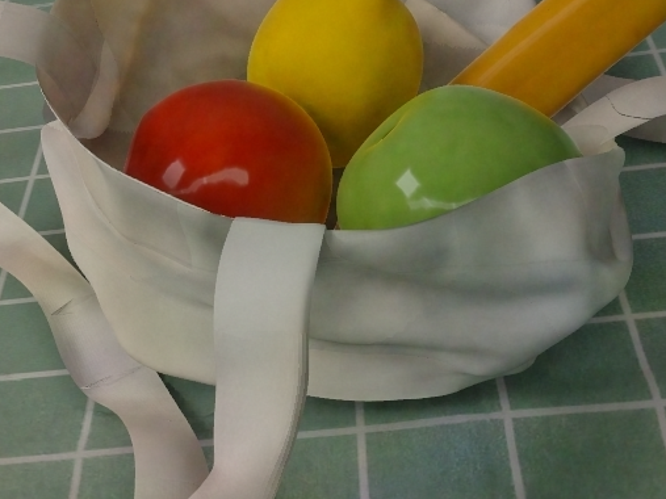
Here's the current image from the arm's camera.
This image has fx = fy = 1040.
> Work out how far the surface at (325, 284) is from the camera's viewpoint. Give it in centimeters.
30cm
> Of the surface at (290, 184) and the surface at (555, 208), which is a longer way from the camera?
The surface at (290, 184)
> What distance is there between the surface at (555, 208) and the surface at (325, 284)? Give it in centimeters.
7cm
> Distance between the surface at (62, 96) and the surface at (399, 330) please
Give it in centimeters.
13cm
